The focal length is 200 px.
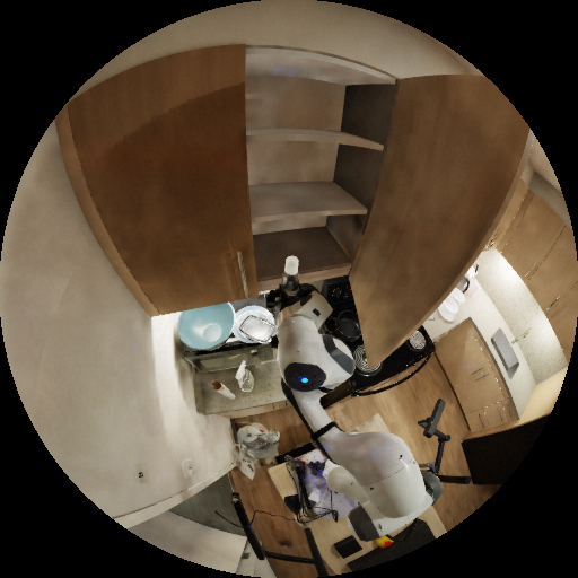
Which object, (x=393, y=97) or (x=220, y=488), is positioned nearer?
(x=393, y=97)

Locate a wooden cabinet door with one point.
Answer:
(160,160)

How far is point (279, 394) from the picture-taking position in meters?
1.03

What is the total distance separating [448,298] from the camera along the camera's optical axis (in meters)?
1.46

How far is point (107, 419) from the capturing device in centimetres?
25.6

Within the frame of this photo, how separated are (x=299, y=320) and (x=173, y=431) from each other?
0.69 m

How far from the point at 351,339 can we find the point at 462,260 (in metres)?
0.99

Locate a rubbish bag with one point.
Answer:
(261, 438)

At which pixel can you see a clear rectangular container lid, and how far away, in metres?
[259,324], 1.001 metres

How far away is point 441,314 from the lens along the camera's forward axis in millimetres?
1419

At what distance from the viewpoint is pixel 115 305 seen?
434mm

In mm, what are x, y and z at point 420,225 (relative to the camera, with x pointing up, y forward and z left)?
(133, 340, -274)

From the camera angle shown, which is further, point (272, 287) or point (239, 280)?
point (272, 287)

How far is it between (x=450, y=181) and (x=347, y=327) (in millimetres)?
1129

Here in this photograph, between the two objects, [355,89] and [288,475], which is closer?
[355,89]

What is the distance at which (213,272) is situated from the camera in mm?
596

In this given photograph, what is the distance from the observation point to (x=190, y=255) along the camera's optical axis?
1.709ft

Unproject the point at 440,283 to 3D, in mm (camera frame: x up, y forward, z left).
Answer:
(9, 287, -273)

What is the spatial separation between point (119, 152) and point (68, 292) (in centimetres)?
32.2

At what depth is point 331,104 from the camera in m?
0.50
